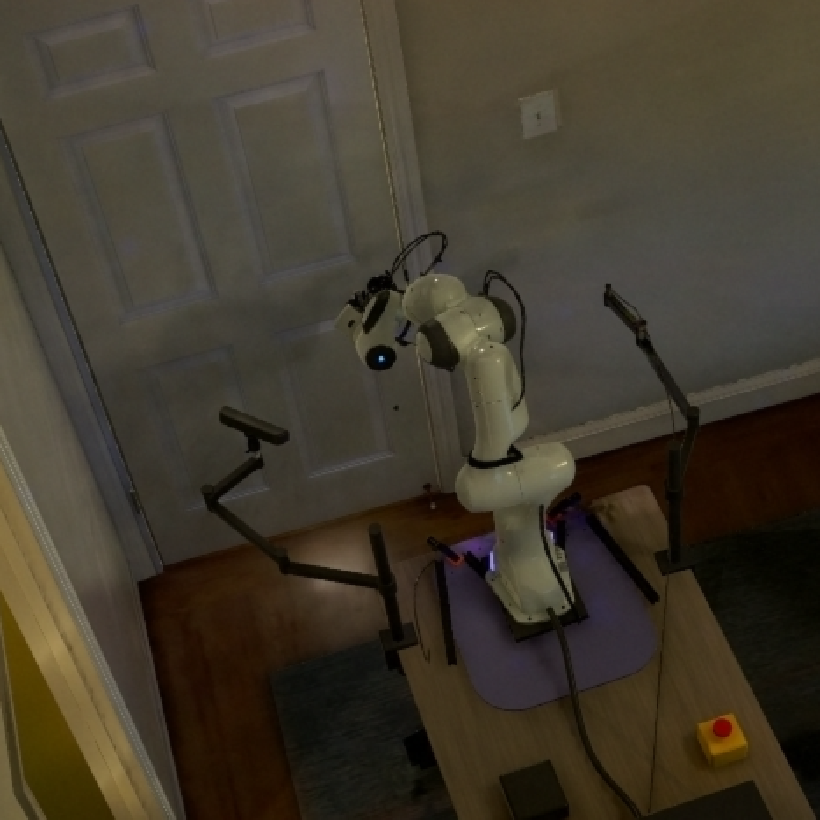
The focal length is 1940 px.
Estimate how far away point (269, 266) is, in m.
4.645
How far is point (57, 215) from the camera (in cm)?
435.1
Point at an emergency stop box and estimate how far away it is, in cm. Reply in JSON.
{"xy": [726, 731], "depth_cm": 397.4}
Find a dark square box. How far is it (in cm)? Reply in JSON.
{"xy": [525, 803], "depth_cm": 396.5}
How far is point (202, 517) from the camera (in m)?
5.308
